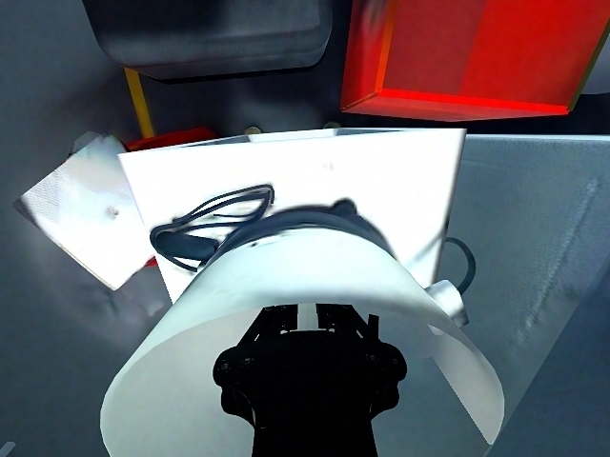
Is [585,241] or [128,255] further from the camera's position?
[128,255]

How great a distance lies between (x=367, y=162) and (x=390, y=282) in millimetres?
142

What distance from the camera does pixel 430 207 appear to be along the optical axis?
258 millimetres

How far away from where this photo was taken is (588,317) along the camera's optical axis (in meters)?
0.258

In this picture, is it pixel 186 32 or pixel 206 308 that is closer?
pixel 206 308

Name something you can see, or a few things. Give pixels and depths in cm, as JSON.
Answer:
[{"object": "white stand", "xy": [414, 200], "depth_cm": 25.4}, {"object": "dark looped cable", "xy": [193, 247], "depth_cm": 24.5}]

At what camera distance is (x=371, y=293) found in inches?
4.65

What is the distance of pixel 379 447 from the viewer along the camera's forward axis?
24.3cm

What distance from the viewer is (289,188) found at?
24.4cm

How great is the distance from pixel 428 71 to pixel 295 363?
0.682 ft

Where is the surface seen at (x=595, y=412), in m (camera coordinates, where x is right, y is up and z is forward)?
(0.426, -0.271, 0.334)

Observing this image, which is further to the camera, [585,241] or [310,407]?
[585,241]

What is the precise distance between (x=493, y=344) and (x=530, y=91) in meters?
0.394

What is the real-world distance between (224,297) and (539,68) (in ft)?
0.650

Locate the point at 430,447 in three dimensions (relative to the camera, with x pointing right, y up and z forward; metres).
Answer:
(0.116, -0.203, 0.212)

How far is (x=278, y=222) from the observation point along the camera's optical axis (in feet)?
0.728

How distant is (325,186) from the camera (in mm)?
244

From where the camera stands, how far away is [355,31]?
136mm
